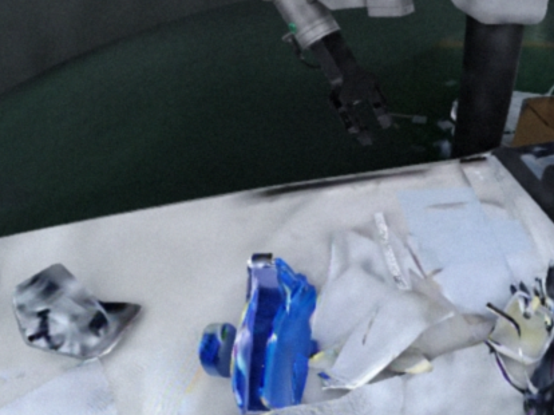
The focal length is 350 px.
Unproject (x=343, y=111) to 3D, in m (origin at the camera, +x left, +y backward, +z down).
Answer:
(-0.082, -0.425, -0.121)

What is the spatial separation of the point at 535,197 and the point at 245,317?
1.735 ft

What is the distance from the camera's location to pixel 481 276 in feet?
1.504

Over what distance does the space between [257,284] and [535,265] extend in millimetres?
431

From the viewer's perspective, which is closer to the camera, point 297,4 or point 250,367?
point 297,4

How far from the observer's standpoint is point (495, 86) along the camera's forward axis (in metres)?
0.606

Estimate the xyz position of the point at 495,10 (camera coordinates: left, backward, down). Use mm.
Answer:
(-379, -469, -359)

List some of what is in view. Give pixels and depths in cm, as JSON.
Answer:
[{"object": "pale blue sheet", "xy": [443, 236], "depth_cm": 51.2}]

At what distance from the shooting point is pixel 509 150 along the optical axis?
55.5cm

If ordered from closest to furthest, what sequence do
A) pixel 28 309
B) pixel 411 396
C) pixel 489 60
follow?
pixel 411 396
pixel 28 309
pixel 489 60

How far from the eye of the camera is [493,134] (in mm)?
697

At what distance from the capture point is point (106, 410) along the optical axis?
1.450 ft

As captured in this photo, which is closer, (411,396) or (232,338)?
(411,396)

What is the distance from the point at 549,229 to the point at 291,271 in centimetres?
44.1

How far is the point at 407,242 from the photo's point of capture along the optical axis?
53.3 cm

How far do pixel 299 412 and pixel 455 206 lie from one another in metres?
0.422

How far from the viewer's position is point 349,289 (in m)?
0.502

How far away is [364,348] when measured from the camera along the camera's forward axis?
421 mm
